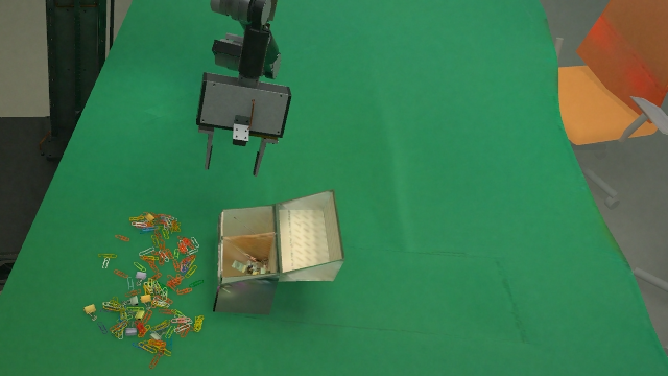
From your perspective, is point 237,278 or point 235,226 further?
point 235,226

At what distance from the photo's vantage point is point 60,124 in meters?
1.934

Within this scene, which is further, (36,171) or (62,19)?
(36,171)

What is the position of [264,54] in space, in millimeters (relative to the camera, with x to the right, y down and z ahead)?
(-117, -225, 1173)

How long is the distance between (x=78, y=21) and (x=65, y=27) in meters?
0.055

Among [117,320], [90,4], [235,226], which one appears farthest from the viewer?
[90,4]

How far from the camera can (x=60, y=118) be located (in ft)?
6.303

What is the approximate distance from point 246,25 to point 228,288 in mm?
444

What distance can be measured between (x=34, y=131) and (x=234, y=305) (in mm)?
1106

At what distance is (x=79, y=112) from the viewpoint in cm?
189.9

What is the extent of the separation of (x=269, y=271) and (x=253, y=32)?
41.2cm

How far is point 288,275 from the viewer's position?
1171 millimetres

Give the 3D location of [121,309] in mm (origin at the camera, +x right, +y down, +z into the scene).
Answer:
(-356, 204, 1165)

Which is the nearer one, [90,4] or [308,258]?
[308,258]

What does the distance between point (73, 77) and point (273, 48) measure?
76.2 centimetres

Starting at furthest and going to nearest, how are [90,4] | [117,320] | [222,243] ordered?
[90,4]
[222,243]
[117,320]

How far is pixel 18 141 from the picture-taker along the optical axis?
6.386 feet

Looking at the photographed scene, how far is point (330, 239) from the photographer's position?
1.239 meters

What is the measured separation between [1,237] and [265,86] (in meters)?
0.878

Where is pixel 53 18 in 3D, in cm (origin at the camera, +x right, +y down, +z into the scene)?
(-68.0, -41.1, 168.7)

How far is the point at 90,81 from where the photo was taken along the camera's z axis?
1875 millimetres

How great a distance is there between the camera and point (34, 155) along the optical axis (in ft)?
6.302

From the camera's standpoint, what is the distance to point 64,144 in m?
1.958
